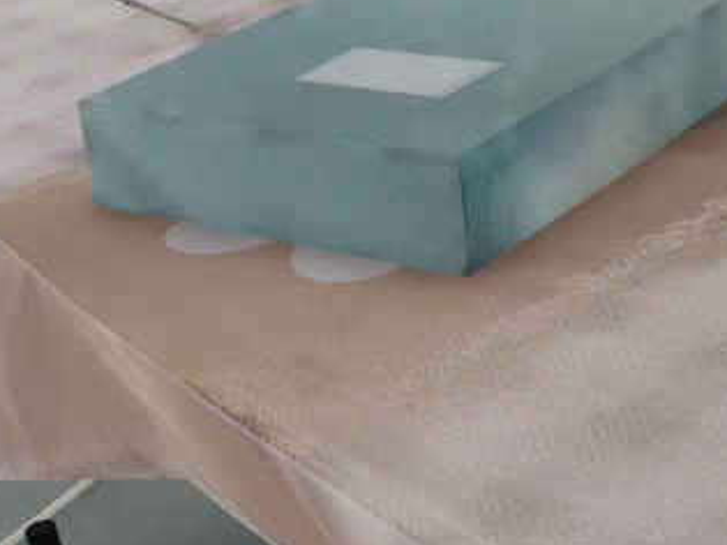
The depth at the flat light blue box @ column 511, row 81 is 33 inches.
The range from the camera to the point at column 393, row 45 is 36 inches.
From the lens, the point at column 197, row 146 is about 33 inches away.
The point at column 435, row 116 lies at roughly 32 inches from the camera.
The actual distance between the flat light blue box @ column 511, row 81 and the point at column 393, row 45 is close to 4 inches.
Of the point at column 199, row 139 and the point at column 160, row 506, the one with the larger depth is the point at column 160, row 506.
The point at column 102, row 139 lies at roughly 35 inches from the camera.
